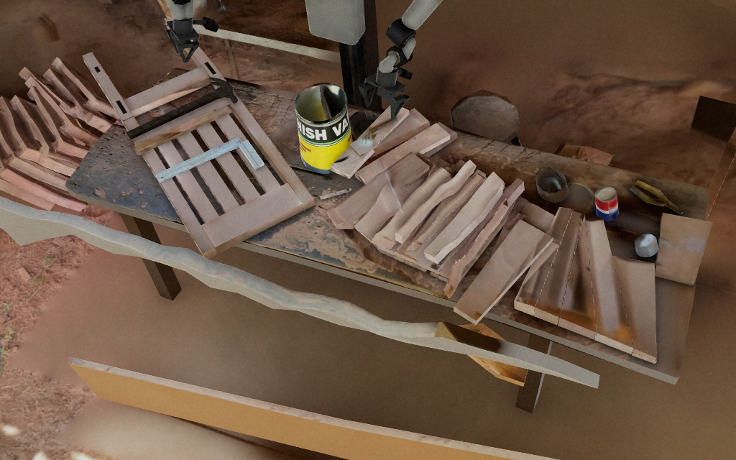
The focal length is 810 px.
Please report the distance between the lens and the large yellow can at (x=315, y=116). Report lengths in feet.
Answer: about 8.0 ft
Tell me the distance between the camera and the open metal tin at (x=548, y=187). Report lengths in feet.
Answer: about 7.6 ft
What's the distance to the pale board at (x=348, y=160) from the camera position? Report lengths in feet.
Answer: about 7.7 ft
What distance separates the wooden slat at (x=499, y=217) from the camera? Report lengths in feet.
Answer: about 7.2 ft
Tell which is farther away: the surface at (x=213, y=85) or the surface at (x=591, y=327).
Answer: the surface at (x=213, y=85)
Compute the depth of the surface at (x=235, y=123) in camera coordinates. Report lengths in feet.
Answer: about 8.2 ft
Straight-line distance, the open metal tin at (x=548, y=187) to the pale board at (x=348, y=160)? Report lengths in feet.
Answer: about 1.9 ft
Give the depth of the surface at (x=47, y=200) relative to the camera. Report lengths in feet.
Answer: about 10.2 ft
